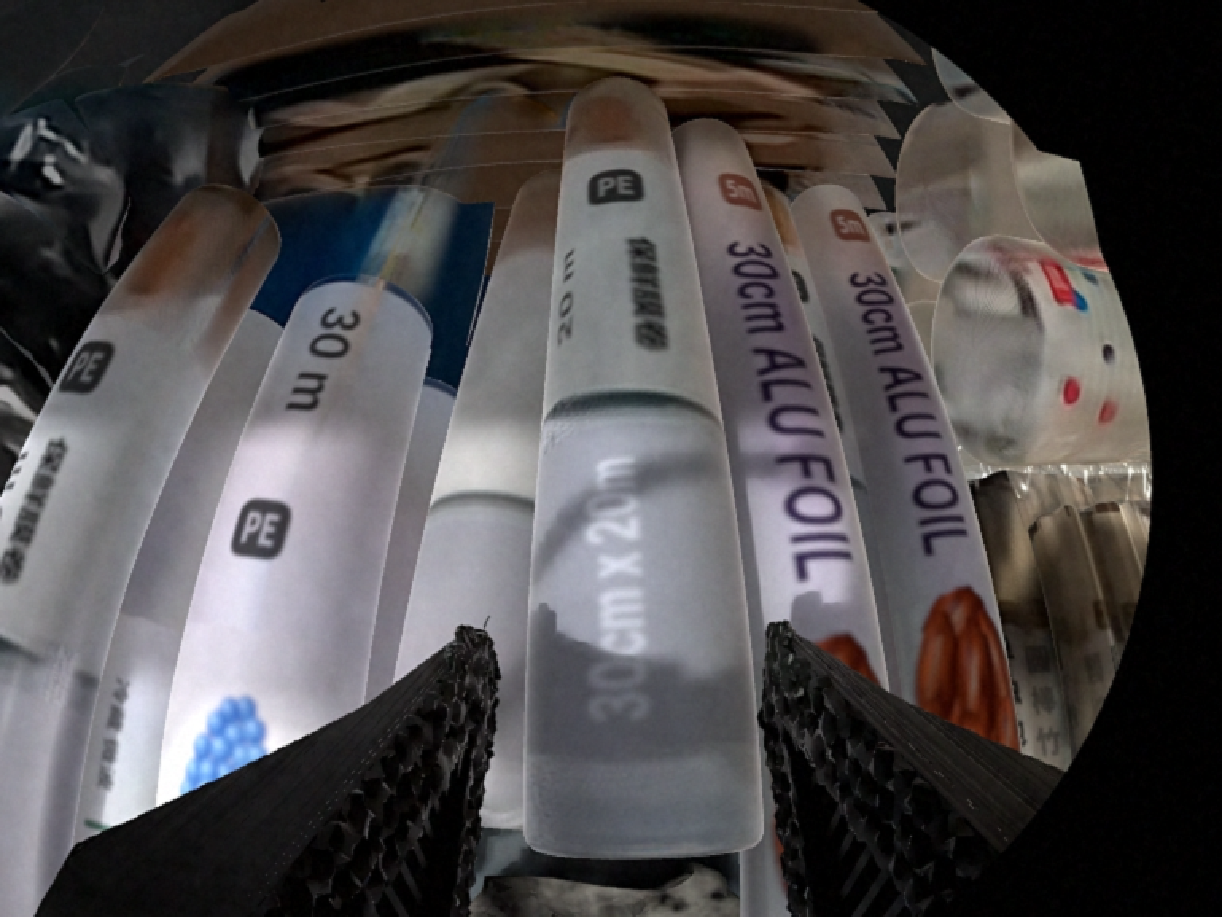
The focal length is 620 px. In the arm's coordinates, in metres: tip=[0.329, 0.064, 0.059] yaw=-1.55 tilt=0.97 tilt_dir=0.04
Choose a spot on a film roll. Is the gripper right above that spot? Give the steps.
Film roll: pixel (239, 642)
Where the gripper would land: (629, 695)
Gap right in the image ≈ -0.096 m
Gap up in the image ≈ 0.005 m
Image right, in the arm's axes = (cos(yaw), sin(yaw)) = (cos(-1.55), sin(-1.55)) = (0.021, -1.000)
Image up, in the arm's axes = (-sin(yaw), cos(yaw)) = (1.000, 0.021)
Move = gap right × image right + gap up × image up = -0.096 × (0.021, -1.000) + 0.005 × (1.000, 0.021) = (0.003, 0.096) m
New position = tip + move = (0.329, 0.064) + (0.003, 0.096) = (0.332, 0.160) m
Length of the move = √(0.003² + 0.096²) = 0.096 m
Lined up (within 0.02 m)? 0.096 ≥ 0.02, so no
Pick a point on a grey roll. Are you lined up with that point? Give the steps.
Grey roll: pixel (618, 387)
Where the gripper would land: (629, 695)
Gap right in the image ≈ -0.001 m
Gap up in the image ≈ 0.055 m
Image right, in the arm's axes = (cos(yaw), sin(yaw)) = (cos(-1.55), sin(-1.55)) = (0.021, -1.000)
Image up, in the arm's axes = (-sin(yaw), cos(yaw)) = (1.000, 0.021)
Move = gap right × image right + gap up × image up = -0.001 × (0.021, -1.000) + 0.055 × (1.000, 0.021) = (0.055, 0.002) m
New position = tip + move = (0.329, 0.064) + (0.055, 0.002) = (0.384, 0.066) m
Length of the move = √(0.055² + 0.002²) = 0.055 m
Lined up (within 0.02 m)? 0.055 ≥ 0.02, so no
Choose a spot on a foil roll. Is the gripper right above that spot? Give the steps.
Foil roll: pixel (875, 328)
Where the gripper would land: (629, 695)
Gap right in the image ≈ 0.085 m
Gap up in the image ≈ 0.113 m
Image right, in the arm's axes = (cos(yaw), sin(yaw)) = (cos(-1.55), sin(-1.55)) = (0.021, -1.000)
Image up, in the arm's axes = (-sin(yaw), cos(yaw)) = (1.000, 0.021)
Move = gap right × image right + gap up × image up = 0.085 × (0.021, -1.000) + 0.113 × (1.000, 0.021) = (0.115, -0.083) m
New position = tip + move = (0.329, 0.064) + (0.115, -0.083) = (0.444, -0.019) m
Length of the move = √(0.115² + (-0.083)²) = 0.142 m
Lined up (within 0.02 m)? 0.142 ≥ 0.02, so no
